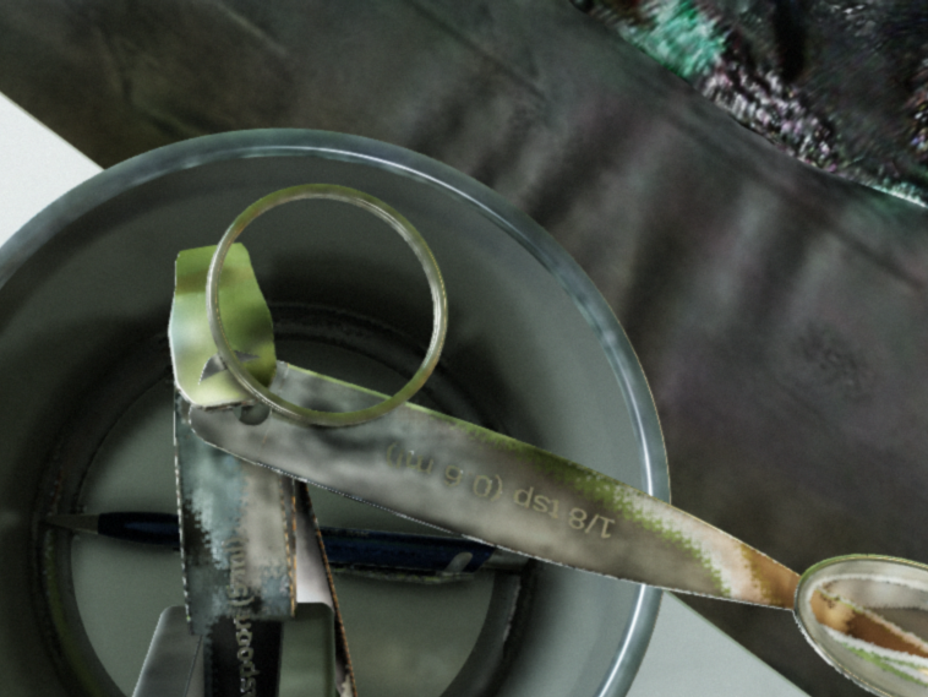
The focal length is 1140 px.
sideways offset the pen @ 422,553 vs gripper
Answer in m.
Answer:
right by 0.038
Quick check: fingertips to the pen @ 422,553, along the approach axis, how far, in m? Just the number.
Answer:
0.174
